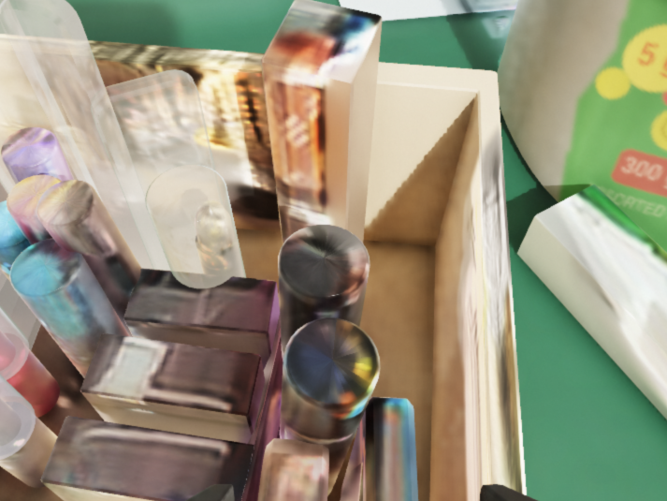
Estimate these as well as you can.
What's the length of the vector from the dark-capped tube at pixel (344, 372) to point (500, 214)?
6.6cm.
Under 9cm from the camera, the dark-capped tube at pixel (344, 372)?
No.
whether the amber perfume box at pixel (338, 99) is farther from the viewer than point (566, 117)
No.
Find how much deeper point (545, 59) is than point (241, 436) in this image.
7.7cm.
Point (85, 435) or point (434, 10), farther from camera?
Point (434, 10).
